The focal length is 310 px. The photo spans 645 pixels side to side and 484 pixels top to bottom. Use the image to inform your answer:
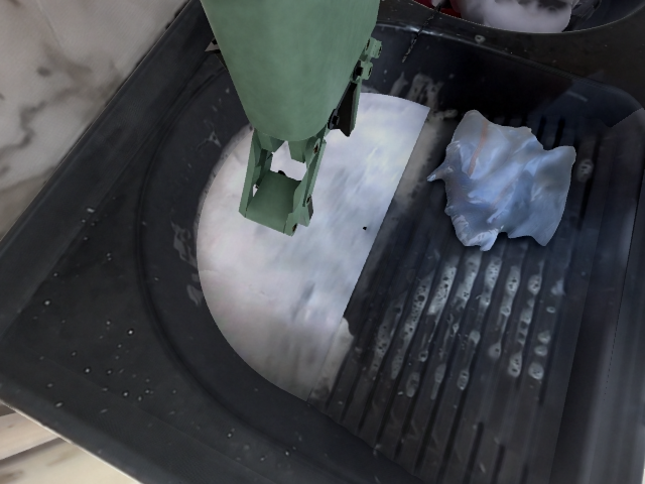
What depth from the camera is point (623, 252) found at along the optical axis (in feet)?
0.96

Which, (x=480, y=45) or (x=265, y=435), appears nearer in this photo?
(x=265, y=435)

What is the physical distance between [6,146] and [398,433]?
41.4 centimetres

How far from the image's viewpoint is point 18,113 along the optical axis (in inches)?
9.30

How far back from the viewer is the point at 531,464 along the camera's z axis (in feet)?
0.88

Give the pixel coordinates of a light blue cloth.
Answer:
(480, 163)

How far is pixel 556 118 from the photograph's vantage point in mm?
390

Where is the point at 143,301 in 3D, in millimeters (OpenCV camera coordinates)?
(-162, 54, 281)

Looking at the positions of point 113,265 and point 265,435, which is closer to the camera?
point 265,435

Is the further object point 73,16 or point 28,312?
point 28,312

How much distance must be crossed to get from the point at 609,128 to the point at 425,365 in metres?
0.35

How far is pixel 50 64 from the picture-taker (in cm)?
24.3

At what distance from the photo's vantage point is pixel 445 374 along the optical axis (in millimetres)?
313

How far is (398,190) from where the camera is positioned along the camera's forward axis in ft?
1.36

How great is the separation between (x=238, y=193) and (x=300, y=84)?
32.2 centimetres

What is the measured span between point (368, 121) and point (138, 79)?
28.5 cm

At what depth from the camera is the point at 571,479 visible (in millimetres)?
245

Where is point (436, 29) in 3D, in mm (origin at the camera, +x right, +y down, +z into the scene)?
(139, -257, 377)
